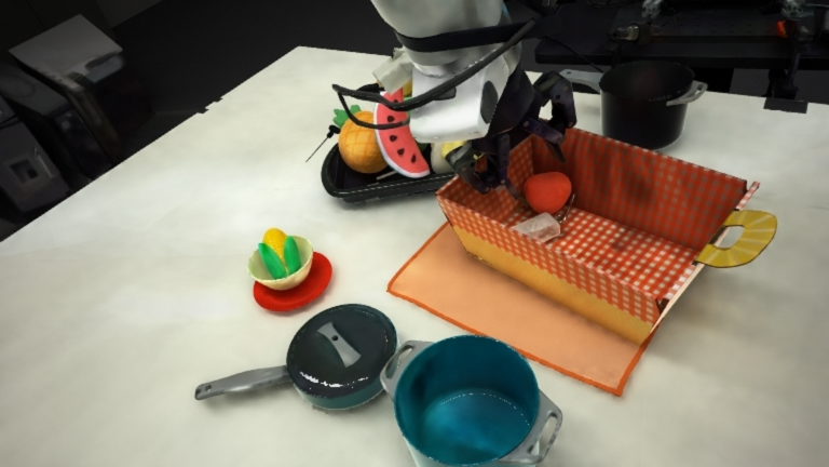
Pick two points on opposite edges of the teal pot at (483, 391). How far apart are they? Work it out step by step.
Real size ≈ 12.3 cm
Opposite edges: (392, 401), (551, 401)
Apparent size = 551 − 392 = 159 px
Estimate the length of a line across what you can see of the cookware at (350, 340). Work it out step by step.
Real size ≈ 11.0 cm
Opposite edges: (301, 390), (380, 311)
Apparent size = √((380 − 301)² + (390 − 311)²) = 112 px
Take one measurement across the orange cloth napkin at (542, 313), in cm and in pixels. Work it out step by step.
Real size ≈ 27.7 cm
Opposite edges: (411, 256), (640, 356)
Apparent size = √((640 − 411)² + (356 − 256)²) = 250 px
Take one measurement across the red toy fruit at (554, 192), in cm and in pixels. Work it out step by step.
Real size ≈ 5.3 cm
Opposite edges: (524, 192), (571, 192)
Apparent size = 571 − 524 = 47 px
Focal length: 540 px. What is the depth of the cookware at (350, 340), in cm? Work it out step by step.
Distance from the camera = focal length × real size / apparent size = 540 × 11.0 / 112 = 53.0 cm
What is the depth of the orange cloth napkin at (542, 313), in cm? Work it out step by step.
Distance from the camera = focal length × real size / apparent size = 540 × 27.7 / 250 = 59.8 cm
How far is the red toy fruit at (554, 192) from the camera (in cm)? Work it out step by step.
Distance from the camera = focal length × real size / apparent size = 540 × 5.3 / 47 = 60.9 cm
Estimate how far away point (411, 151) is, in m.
0.720
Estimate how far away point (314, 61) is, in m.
1.181
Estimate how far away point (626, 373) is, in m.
0.494
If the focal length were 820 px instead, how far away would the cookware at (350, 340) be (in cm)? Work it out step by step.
Distance from the camera = focal length × real size / apparent size = 820 × 11.0 / 112 = 80.5 cm
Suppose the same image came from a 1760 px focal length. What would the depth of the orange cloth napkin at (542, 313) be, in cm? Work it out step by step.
Distance from the camera = focal length × real size / apparent size = 1760 × 27.7 / 250 = 195.0 cm
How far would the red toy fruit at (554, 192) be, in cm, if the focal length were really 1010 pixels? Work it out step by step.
Distance from the camera = focal length × real size / apparent size = 1010 × 5.3 / 47 = 113.9 cm
